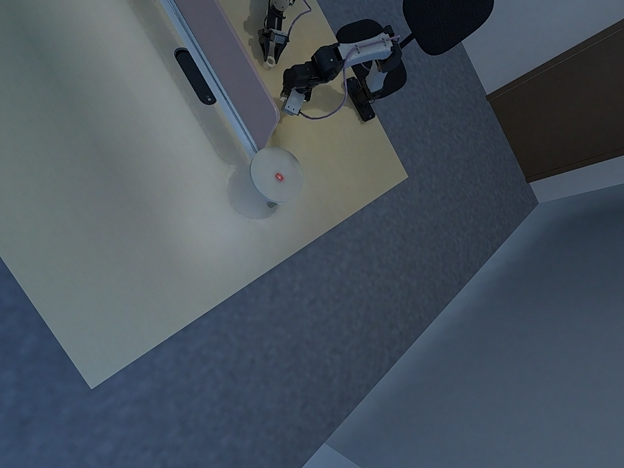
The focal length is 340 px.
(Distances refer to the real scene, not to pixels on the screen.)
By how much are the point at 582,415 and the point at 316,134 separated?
5.031ft

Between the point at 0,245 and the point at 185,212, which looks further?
the point at 185,212

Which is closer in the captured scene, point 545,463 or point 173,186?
point 173,186

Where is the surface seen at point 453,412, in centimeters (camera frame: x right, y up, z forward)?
(69.9, -88.3, 169.1)

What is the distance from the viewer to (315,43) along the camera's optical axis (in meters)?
1.470

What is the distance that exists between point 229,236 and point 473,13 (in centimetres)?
175.7

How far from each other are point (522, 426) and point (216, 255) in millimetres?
1445

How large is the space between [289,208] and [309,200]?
93 mm

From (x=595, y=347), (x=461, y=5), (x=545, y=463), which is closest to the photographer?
(x=545, y=463)

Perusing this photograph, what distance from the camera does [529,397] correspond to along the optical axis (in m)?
1.542

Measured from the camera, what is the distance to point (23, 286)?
853 millimetres

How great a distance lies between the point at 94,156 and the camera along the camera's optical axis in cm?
98.0

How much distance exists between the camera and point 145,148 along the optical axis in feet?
3.453

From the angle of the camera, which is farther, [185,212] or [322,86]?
[322,86]

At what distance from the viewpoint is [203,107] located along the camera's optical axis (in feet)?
3.833

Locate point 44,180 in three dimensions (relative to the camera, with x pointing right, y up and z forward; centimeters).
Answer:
(-71.6, 14.4, 91.2)

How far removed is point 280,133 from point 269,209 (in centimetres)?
30.8

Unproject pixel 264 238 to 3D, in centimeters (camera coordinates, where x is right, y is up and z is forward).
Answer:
(-16.7, -1.6, 119.5)

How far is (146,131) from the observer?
41.86 inches

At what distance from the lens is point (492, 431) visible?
148.7cm

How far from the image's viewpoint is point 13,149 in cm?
89.2

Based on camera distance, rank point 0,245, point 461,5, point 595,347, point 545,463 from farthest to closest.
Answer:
point 461,5 → point 595,347 → point 545,463 → point 0,245

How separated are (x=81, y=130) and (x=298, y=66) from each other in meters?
0.648
